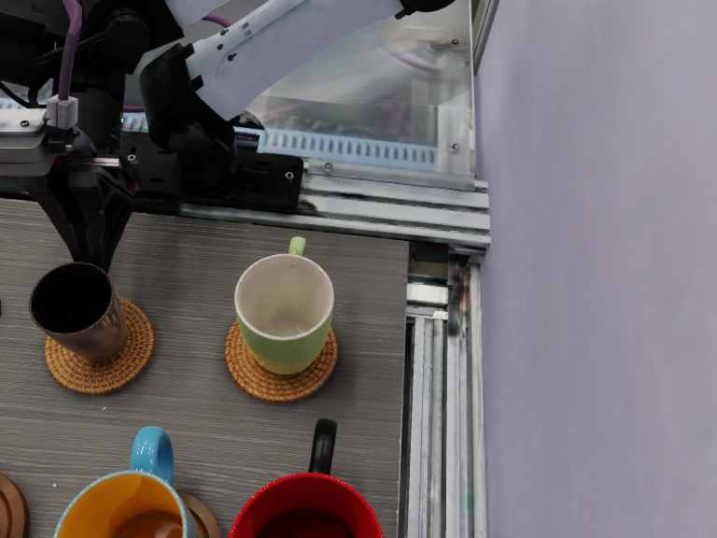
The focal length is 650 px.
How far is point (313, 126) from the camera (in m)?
0.780
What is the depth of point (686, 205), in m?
0.320
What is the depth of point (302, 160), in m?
0.735
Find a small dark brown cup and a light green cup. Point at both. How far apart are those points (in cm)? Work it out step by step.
Small dark brown cup: at (89, 294), depth ≈ 58.6 cm
Light green cup: at (282, 289), depth ≈ 60.0 cm
Difference in the image plane ≈ 17.2 cm
Depth difference = 60.0 − 58.6 = 1.4 cm
Total distance = √(difference in the image plane² + depth difference²) = √(17.2² + 1.4²) = 17.3 cm
